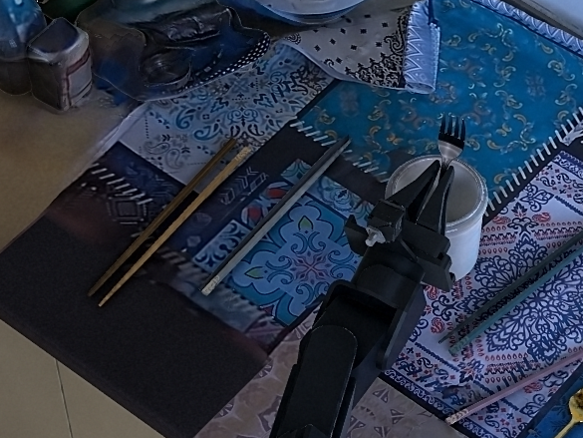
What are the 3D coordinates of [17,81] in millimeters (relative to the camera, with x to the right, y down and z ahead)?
(-282, -142, 2271)

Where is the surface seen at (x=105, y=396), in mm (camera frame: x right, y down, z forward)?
(-187, 178, 2209)

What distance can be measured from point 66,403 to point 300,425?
528 mm

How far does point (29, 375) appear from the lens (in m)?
2.316

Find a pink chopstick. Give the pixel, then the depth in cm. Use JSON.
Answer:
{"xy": [462, 412], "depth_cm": 204.1}

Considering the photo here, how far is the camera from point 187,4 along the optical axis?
228.9 cm

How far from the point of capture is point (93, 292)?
84.29 inches

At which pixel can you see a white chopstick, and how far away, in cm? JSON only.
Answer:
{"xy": [247, 246], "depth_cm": 216.6}

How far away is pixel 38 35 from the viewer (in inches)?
88.45

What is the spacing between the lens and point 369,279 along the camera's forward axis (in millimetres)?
1956

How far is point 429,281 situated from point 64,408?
492 mm

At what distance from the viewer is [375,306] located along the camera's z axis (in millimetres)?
1978

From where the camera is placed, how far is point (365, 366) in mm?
1926

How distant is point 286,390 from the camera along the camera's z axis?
1870 mm
